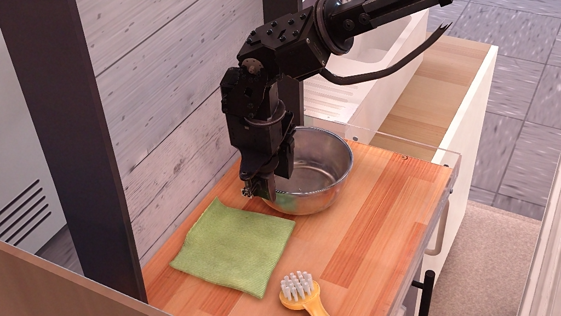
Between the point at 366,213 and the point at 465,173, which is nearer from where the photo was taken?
the point at 366,213

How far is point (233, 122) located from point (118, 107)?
4.33 inches

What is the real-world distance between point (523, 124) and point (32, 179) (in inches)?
46.82

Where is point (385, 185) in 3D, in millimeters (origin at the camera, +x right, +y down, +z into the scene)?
(121, 31, 740)

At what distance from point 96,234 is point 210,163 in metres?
0.202

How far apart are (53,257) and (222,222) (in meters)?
0.803

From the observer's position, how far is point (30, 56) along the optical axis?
443 millimetres

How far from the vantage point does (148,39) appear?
562mm

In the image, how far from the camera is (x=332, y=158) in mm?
752

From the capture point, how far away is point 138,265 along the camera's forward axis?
56.0 cm

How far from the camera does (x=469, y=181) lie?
129.4 cm

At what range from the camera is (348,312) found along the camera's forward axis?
0.605 m

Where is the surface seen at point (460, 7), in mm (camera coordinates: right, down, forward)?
(606, -504, 2167)

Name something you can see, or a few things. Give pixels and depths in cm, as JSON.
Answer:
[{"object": "green cloth", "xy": [245, 267], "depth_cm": 64.4}, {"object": "yellow brush", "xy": [308, 291], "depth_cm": 59.6}]

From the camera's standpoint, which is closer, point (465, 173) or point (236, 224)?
point (236, 224)

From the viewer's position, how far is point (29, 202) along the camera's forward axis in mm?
1264

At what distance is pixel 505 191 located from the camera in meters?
1.472
